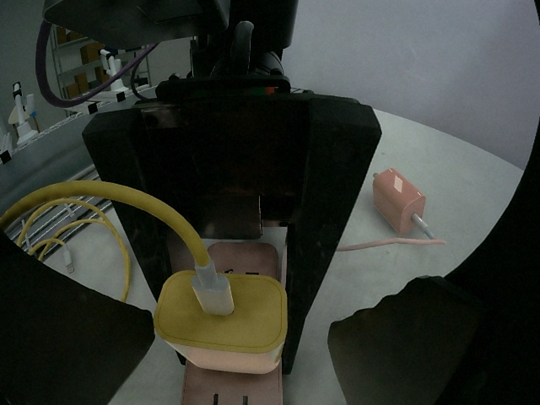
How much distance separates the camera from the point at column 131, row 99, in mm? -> It's roughly 608 millimetres from the lens.
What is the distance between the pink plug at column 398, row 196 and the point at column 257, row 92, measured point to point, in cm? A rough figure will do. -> Estimated: 15 centimetres.
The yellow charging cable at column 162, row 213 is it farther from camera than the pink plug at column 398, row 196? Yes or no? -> no
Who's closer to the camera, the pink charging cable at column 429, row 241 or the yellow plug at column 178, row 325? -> The yellow plug is closer.
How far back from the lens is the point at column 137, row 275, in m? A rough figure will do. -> Approximately 0.15 metres.
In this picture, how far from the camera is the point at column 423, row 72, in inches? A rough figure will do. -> About 17 inches.
